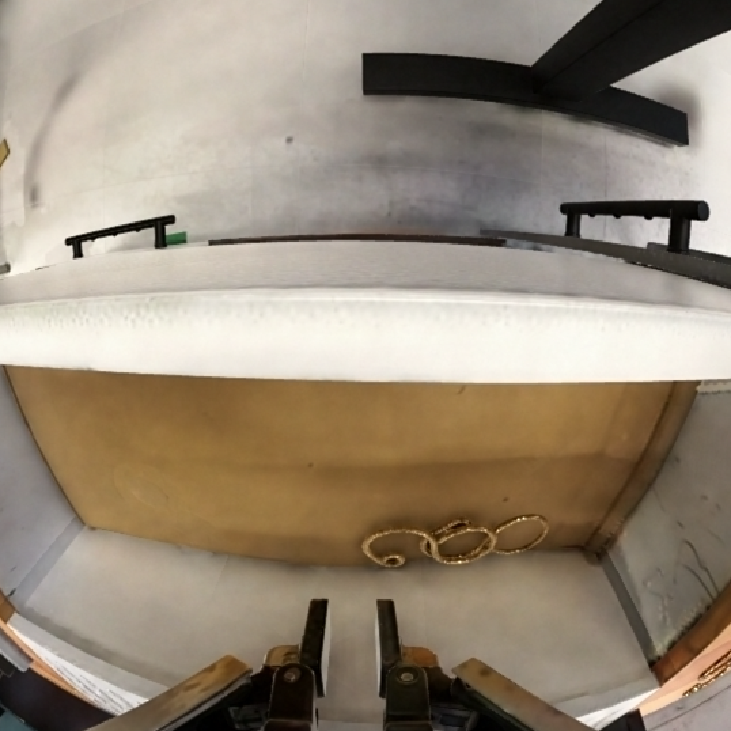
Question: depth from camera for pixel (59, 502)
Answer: It's roughly 167 mm from the lens.

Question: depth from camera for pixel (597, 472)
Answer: It's roughly 149 mm from the lens.

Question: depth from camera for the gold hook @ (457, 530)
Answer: It's roughly 168 mm from the lens.

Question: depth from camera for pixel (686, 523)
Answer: It's roughly 109 mm from the lens.

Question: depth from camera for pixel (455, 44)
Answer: It's roughly 441 mm from the lens.

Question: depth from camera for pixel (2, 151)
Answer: It's roughly 489 mm from the lens.

